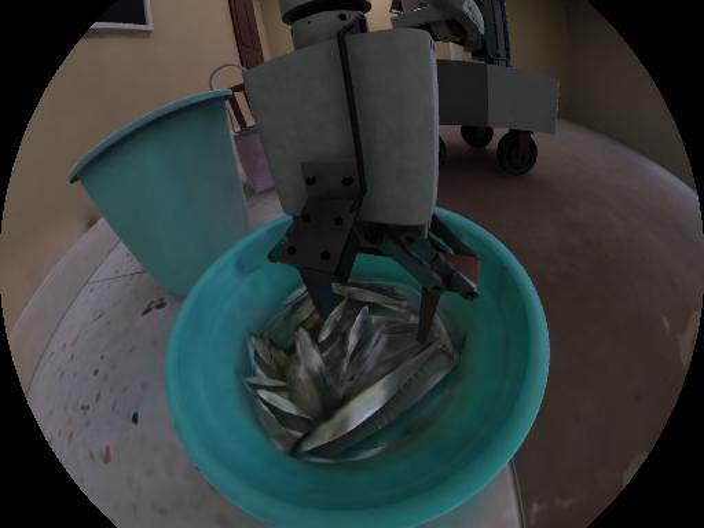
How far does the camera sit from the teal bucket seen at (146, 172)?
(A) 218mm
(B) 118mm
(A)
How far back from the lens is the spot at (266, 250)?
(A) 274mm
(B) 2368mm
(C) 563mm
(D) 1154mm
(A)
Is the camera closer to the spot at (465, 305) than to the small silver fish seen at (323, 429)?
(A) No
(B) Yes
(A)
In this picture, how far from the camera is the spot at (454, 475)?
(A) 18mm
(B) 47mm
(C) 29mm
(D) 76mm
(D)
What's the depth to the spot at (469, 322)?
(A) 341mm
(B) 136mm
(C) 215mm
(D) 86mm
(C)
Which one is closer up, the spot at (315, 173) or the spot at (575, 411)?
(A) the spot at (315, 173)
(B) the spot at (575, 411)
(A)
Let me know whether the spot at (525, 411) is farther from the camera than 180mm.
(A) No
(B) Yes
(A)
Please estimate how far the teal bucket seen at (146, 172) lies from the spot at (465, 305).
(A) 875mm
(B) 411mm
(B)
